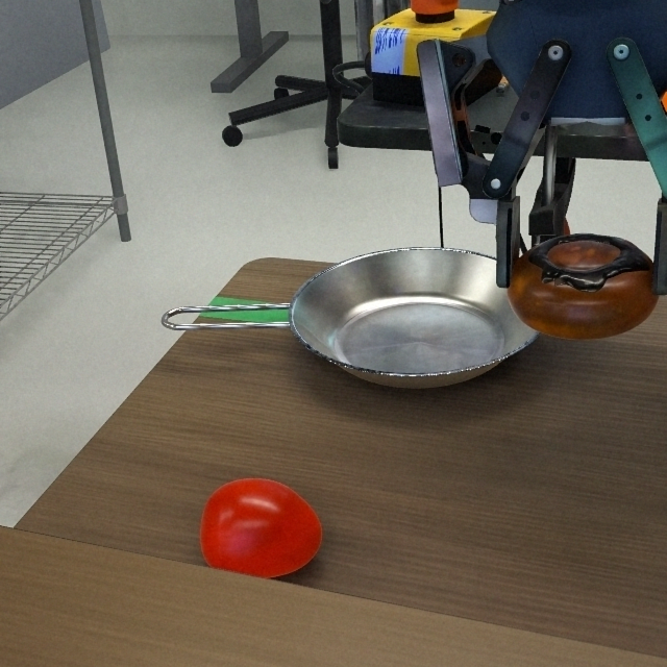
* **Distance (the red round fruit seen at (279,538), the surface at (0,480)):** 53.6 inches
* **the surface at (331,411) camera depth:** 19.9 inches
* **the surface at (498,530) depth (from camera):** 16.6 inches
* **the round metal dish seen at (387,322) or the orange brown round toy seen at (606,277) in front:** the orange brown round toy
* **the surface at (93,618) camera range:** 8.5 inches
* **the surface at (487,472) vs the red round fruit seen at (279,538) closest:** the red round fruit seen at (279,538)
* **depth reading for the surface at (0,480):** 64.6 inches
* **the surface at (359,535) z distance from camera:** 16.8 inches
